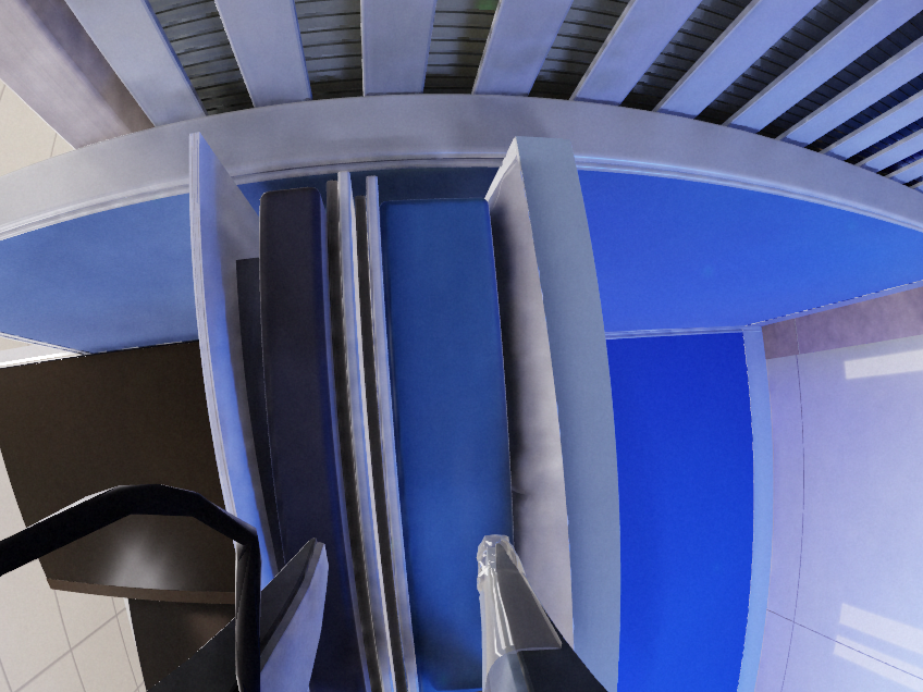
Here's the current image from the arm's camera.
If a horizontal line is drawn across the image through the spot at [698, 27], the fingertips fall below it.
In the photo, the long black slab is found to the left of the gripper.
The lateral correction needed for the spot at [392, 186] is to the left.
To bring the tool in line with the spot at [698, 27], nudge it right.
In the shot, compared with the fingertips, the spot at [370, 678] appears lower.
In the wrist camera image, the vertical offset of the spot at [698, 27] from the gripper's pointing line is 156 millimeters up.
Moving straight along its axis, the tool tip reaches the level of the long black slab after 24 millimeters.
